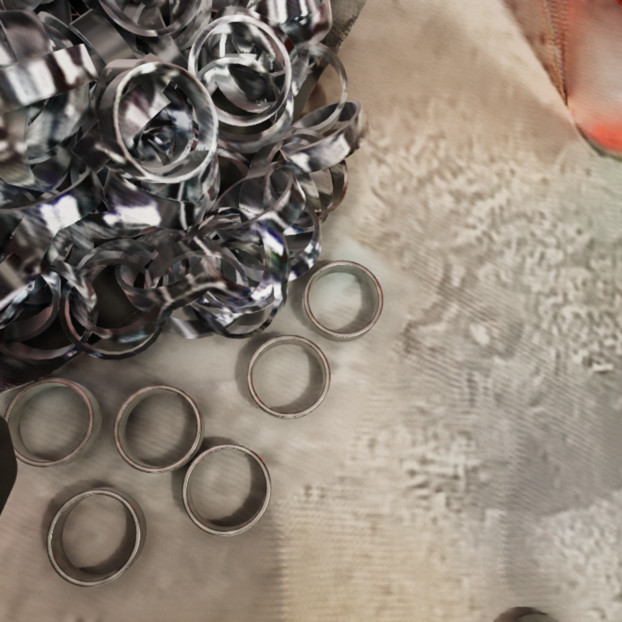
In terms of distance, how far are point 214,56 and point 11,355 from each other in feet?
0.529

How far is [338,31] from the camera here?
0.288 m

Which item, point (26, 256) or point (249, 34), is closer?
point (26, 256)

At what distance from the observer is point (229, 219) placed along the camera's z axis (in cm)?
24.7

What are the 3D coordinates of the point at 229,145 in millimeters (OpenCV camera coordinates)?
(-38, -78, 260)

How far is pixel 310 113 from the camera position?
0.930 feet

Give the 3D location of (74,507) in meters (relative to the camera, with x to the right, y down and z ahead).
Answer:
(-0.103, 0.085, 0.241)

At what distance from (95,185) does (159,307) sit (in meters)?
0.058

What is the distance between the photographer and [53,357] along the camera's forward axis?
23.7 cm

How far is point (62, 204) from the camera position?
219 millimetres

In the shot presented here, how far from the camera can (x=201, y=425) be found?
24.2 cm

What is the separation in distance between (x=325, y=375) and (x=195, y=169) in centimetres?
10.5

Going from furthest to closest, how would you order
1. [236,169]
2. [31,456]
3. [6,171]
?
[236,169] → [31,456] → [6,171]

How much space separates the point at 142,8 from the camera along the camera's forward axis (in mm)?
248

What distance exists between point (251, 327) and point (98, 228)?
80 mm

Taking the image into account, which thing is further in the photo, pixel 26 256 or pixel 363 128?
pixel 363 128

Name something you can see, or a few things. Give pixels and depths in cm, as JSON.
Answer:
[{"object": "silver metal ring", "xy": [219, 531], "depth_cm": 23.2}, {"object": "loose metal ring", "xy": [31, 389], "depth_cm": 24.2}]

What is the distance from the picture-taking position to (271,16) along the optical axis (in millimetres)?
250
